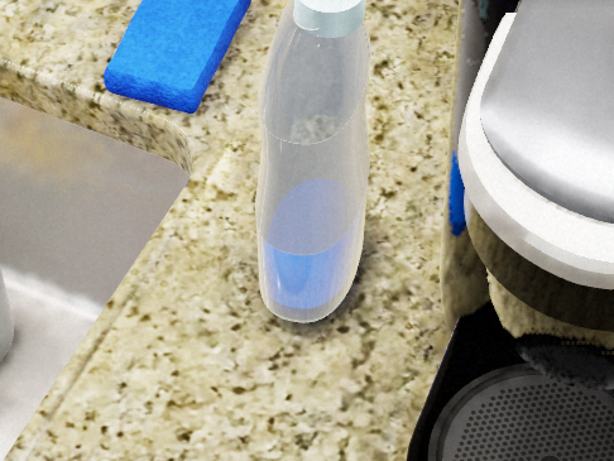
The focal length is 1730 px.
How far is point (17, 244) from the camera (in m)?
1.265
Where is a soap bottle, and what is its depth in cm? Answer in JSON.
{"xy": [307, 162], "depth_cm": 85.4}
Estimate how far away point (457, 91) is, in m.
0.813
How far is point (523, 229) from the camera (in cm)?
63.6
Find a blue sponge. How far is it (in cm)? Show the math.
Location: (183, 63)
Edges: (130, 20), (218, 65)
Apparent size = √((218 - 130)² + (65 - 20)²) = 99 px
Physical size ≈ 6.4 cm
Distance from the camera = focal length · physical size / apparent size = 1730 · 6.4 / 99 = 111.8 cm
